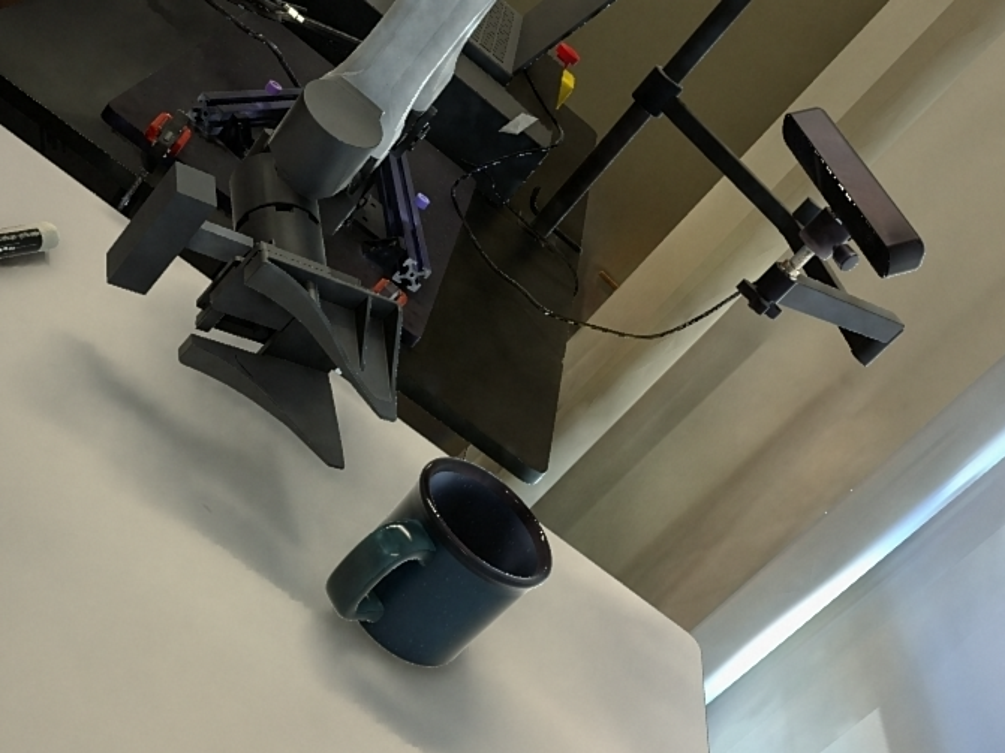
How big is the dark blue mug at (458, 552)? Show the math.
Physical size ≈ 13.3 cm
Edges: (378, 643), (513, 491)
Apparent size = √((513 − 378)² + (643 − 491)²) = 203 px
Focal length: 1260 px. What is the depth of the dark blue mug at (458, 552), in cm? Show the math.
Distance = focal length × physical size / apparent size = 1260 × 13.3 / 203 = 82.6 cm
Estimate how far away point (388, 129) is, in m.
0.872
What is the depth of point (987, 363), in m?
1.354
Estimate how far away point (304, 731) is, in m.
0.686
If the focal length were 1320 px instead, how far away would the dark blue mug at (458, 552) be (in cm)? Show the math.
Distance = focal length × physical size / apparent size = 1320 × 13.3 / 203 = 86.5 cm
